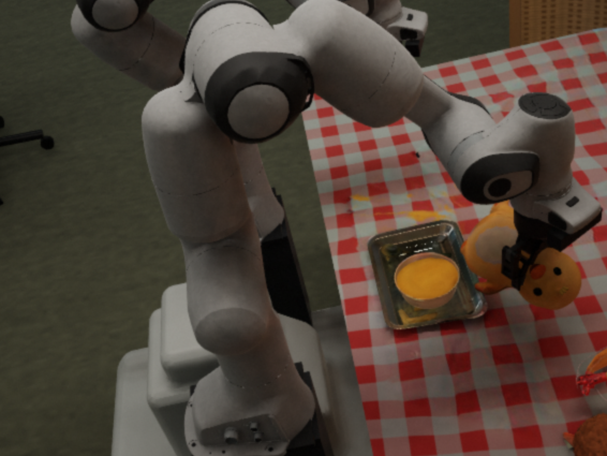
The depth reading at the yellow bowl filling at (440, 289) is 1.42 m.
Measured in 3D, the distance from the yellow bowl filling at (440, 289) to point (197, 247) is 0.50 m.
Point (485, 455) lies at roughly 1.23 m from the camera.
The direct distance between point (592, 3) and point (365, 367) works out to 1.40 m.
